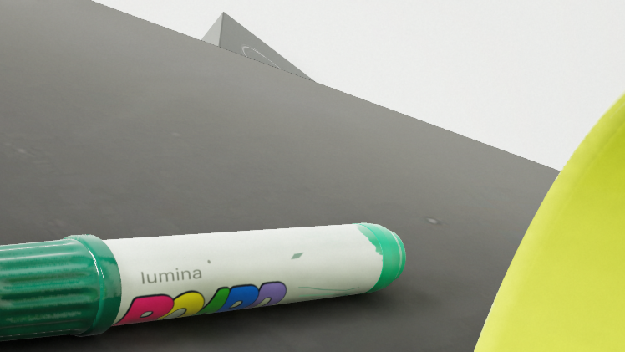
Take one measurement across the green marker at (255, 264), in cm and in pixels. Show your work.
Physical span ≈ 1.6 cm
Opposite edges: (252, 230), (260, 306)
Span in pixels = √((260 − 252)² + (306 − 230)²) = 76 px
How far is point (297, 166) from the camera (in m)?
0.332
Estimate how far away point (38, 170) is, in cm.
26.8
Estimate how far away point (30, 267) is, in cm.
18.0
